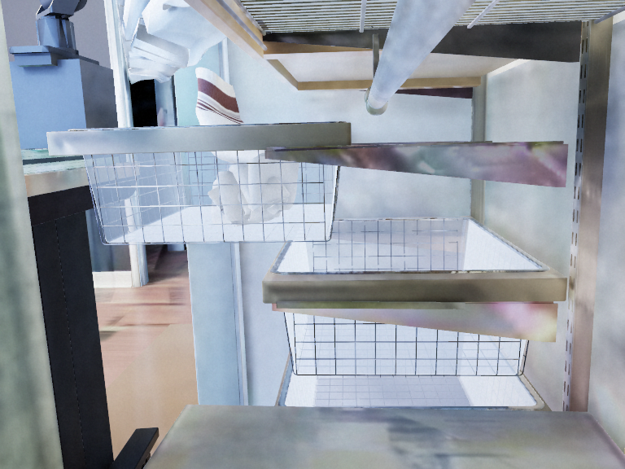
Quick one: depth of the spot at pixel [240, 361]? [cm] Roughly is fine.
144
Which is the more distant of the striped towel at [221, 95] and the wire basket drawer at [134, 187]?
striped towel
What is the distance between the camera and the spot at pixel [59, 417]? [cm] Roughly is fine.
108
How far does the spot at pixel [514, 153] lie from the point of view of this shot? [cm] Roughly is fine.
71
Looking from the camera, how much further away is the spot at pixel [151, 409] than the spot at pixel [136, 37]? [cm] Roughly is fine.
77
